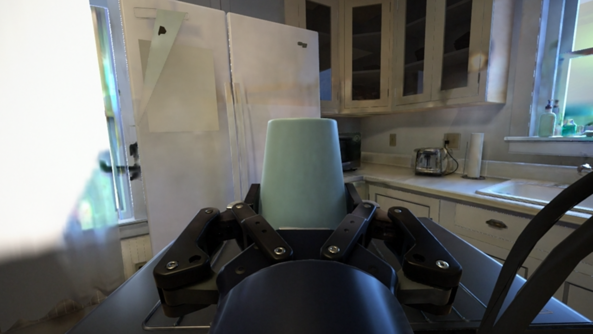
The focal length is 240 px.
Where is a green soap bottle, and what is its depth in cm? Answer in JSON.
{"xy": [546, 123], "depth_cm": 134.5}
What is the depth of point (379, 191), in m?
1.691
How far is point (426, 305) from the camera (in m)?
0.114
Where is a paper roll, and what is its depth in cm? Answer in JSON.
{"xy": [474, 172], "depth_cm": 156.1}
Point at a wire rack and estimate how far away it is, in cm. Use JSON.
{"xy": [204, 327], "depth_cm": 15.7}
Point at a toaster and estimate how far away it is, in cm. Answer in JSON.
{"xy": [426, 157], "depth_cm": 165.1}
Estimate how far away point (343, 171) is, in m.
1.975
